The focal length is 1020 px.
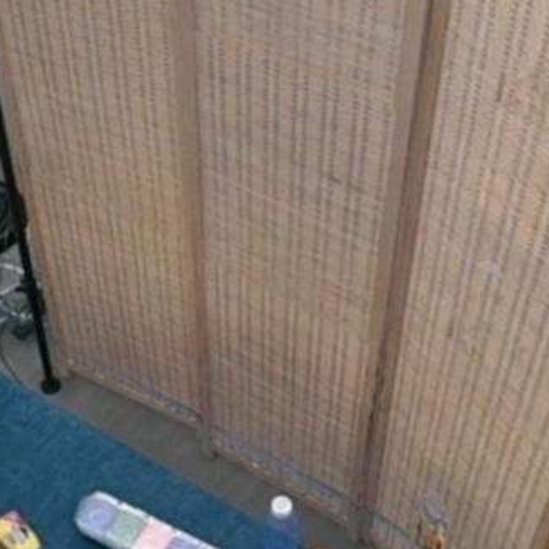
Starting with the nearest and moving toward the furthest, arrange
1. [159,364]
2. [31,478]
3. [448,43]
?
[448,43], [31,478], [159,364]

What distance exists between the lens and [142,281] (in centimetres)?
243.9

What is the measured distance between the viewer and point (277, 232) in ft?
6.61

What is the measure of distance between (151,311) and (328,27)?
3.502 feet

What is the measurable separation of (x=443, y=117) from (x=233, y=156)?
48.4 cm

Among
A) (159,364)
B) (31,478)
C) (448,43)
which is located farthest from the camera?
(159,364)

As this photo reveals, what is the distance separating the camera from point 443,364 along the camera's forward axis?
6.232 feet

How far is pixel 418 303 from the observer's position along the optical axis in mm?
1899

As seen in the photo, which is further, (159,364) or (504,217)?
(159,364)

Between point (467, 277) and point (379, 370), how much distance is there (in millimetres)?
428

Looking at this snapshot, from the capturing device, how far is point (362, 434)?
225.6 cm

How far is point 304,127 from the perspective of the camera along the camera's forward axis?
1.80 meters

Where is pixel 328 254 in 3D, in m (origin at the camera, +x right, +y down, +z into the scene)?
(0.103, -0.039, 1.965)

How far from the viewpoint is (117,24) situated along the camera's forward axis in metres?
1.94

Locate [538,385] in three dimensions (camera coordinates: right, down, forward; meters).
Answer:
(0.428, 0.182, 1.657)

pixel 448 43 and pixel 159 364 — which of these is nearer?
pixel 448 43

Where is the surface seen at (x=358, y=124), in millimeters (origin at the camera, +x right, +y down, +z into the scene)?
(141, -252, 1722)

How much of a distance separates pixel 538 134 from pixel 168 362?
1412 millimetres

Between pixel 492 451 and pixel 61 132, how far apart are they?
3.715ft

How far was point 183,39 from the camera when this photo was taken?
72.41 inches

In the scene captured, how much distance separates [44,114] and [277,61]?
69.0cm

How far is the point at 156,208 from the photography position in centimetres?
223.5

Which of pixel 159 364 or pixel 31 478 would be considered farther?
pixel 159 364
